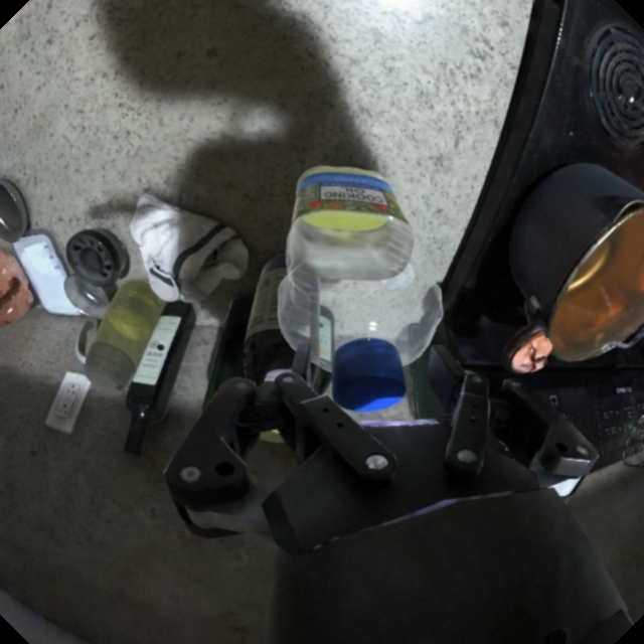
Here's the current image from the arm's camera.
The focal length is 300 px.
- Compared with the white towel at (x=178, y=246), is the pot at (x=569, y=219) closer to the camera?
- Yes.
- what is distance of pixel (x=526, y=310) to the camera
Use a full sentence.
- From the viewpoint of this photo, pixel (x=526, y=310) is 291 millimetres away.
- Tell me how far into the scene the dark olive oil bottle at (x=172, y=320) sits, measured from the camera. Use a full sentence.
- The estimated depth of the dark olive oil bottle at (x=172, y=320) from the camera is 452 millimetres.
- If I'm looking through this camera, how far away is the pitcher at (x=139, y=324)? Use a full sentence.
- The range from the camera to the pitcher at (x=139, y=324) is 411 millimetres.
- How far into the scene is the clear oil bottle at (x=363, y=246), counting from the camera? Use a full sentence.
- The scene depth at the clear oil bottle at (x=363, y=246) is 208 millimetres.
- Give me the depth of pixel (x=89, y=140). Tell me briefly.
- The distance between the lens and pixel (x=89, y=140) is 264 millimetres.
